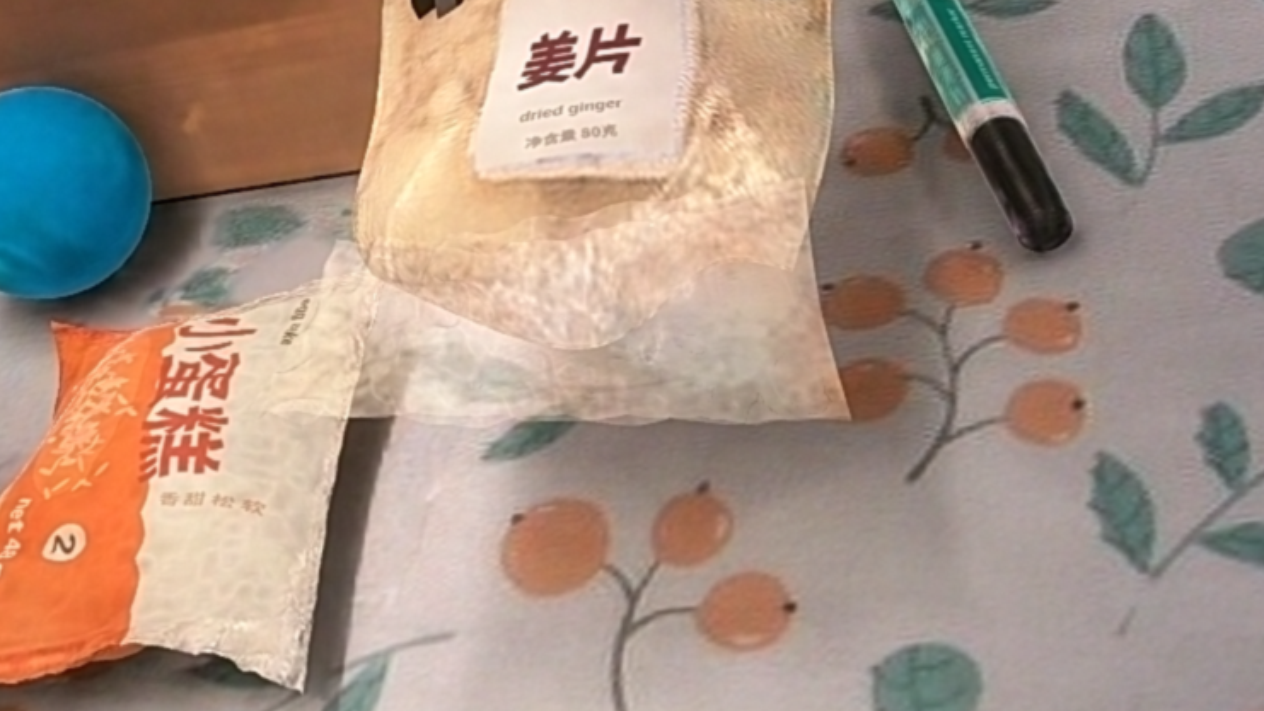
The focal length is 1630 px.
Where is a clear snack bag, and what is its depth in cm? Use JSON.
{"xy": [545, 109], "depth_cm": 32.8}
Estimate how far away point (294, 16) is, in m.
0.479
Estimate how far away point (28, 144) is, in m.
0.458
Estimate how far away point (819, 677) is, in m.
0.323
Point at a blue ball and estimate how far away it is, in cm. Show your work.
Location: (28, 196)
Endpoints: (40, 86), (40, 297)
Size in pixels = 297 - 86 = 211 px
True size ≈ 6.2 cm
Depth = focal length · true size / size in pixels = 1630 · 6.2 / 211 = 47.9 cm
